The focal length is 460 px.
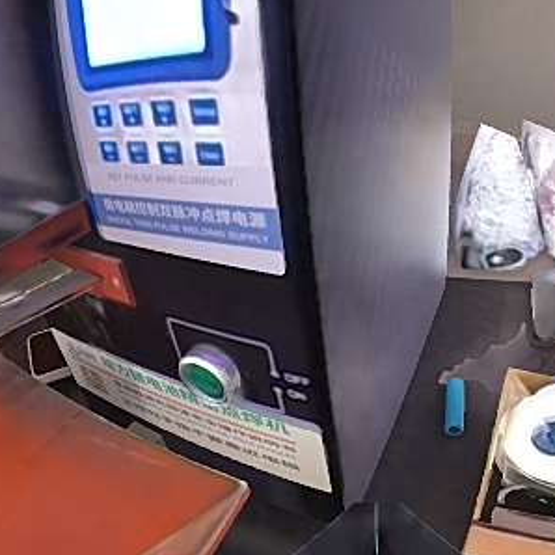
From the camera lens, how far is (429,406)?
349 millimetres

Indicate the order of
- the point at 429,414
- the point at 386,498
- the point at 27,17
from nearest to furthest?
the point at 27,17 < the point at 386,498 < the point at 429,414

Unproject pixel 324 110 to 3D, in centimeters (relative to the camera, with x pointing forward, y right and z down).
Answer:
(15.0, 1.5, -5.6)

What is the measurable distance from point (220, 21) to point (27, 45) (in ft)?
0.31

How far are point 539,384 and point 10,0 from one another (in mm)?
369

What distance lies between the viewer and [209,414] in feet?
0.84

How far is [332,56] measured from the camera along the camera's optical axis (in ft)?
0.48

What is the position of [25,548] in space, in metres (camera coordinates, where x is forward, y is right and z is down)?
(0.166, -0.118, 0.123)

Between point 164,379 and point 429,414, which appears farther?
point 429,414

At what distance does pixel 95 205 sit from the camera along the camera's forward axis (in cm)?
20.7

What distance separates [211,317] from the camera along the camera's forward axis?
0.21 meters

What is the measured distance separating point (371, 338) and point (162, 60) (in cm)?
17.0

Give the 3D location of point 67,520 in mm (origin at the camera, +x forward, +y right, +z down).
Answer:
(180, -99, 111)

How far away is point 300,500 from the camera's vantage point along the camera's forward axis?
268mm

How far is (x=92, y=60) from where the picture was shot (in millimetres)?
164

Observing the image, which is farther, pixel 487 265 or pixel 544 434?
pixel 487 265

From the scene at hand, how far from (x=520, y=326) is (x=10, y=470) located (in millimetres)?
425

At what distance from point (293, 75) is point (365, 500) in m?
0.27

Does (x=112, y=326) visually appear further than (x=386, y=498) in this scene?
No

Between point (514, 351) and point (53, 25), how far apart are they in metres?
0.42

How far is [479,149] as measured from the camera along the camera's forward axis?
627 millimetres

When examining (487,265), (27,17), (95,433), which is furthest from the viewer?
(487,265)

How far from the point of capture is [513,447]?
24.8 cm
